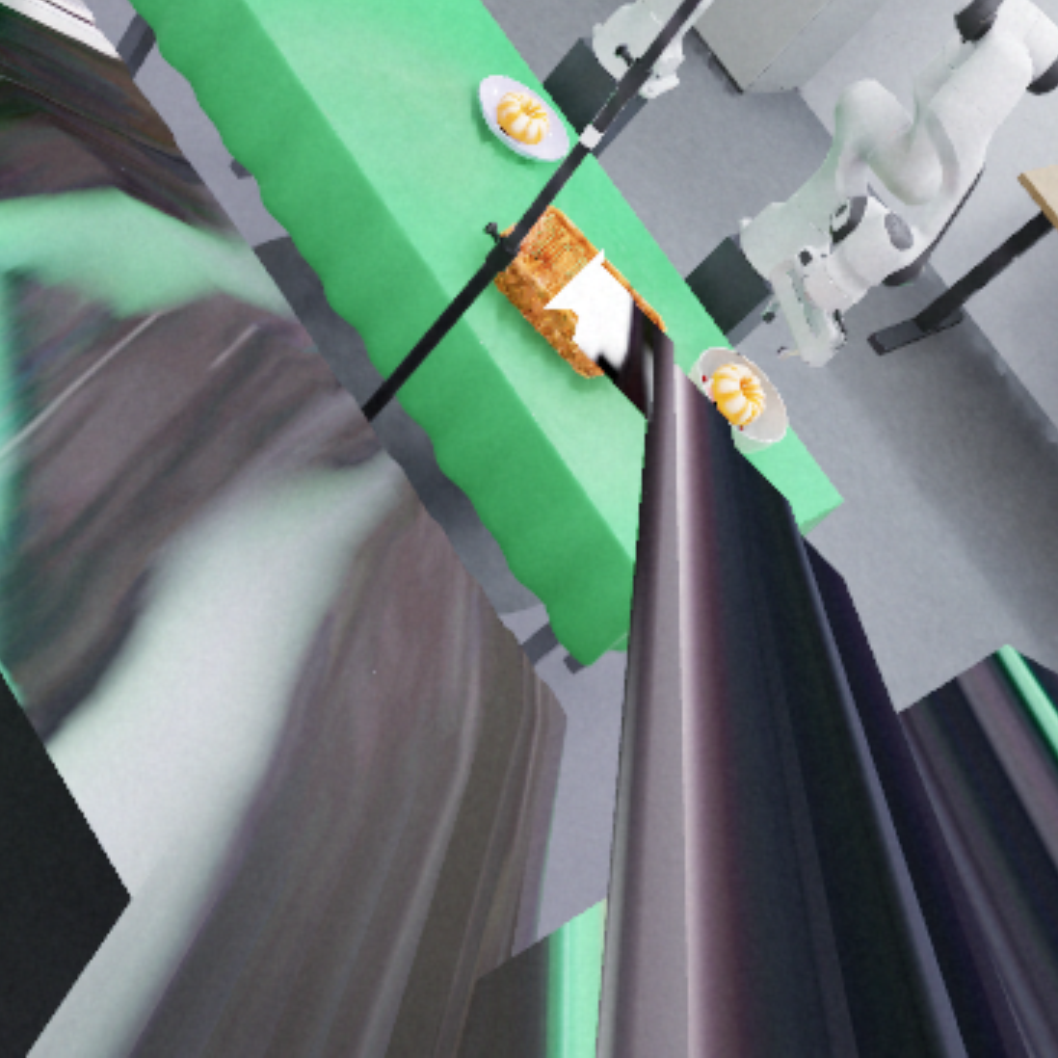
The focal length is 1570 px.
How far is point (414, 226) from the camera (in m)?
2.571
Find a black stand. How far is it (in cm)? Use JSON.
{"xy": [622, 93], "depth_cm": 199.2}
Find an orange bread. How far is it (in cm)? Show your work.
Location: (530, 114)
Edge pixels: (503, 97), (544, 138)
Size in pixels = √((544 − 503)² + (138 − 97)²) = 58 px
Actual size ≈ 10.6 cm
Distance from the camera = focal length × actual size ÷ size in pixels = 1570 × 10.6 ÷ 58 = 286.9 cm
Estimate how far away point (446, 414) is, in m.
2.587
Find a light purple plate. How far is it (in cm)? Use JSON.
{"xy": [556, 131], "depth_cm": 298.0}
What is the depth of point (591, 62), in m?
3.090
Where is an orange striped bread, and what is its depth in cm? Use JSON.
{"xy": [732, 397], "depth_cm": 271.4}
